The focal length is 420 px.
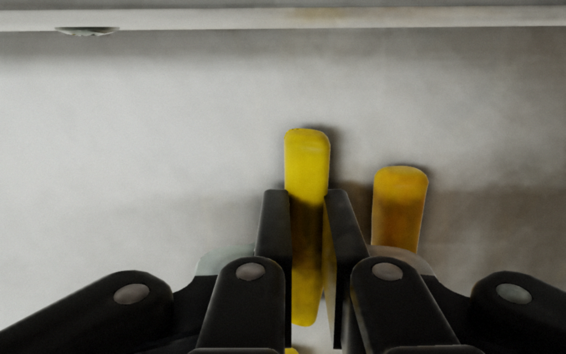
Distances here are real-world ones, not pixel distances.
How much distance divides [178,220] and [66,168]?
1.37 inches

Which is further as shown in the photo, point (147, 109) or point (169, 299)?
point (147, 109)

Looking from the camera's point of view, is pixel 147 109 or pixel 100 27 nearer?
pixel 100 27

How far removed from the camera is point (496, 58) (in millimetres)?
110

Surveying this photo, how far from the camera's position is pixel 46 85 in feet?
0.36

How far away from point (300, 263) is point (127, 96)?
6.5cm

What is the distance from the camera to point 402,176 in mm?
109

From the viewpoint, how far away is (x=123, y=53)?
0.11 m

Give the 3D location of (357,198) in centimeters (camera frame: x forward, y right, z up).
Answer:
(12.2, 2.2, -0.6)

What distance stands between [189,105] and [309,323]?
0.227ft

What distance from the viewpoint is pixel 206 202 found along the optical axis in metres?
0.12

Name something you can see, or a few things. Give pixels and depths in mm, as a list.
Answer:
- yellow toy fry (402, 207): 110 mm

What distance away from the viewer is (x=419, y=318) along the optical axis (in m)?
0.06

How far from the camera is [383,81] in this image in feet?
0.36

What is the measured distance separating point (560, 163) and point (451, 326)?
0.08m

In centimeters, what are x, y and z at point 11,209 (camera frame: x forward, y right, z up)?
(12.2, -8.0, -1.0)

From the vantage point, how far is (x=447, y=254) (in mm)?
129

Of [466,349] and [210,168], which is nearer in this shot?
[466,349]
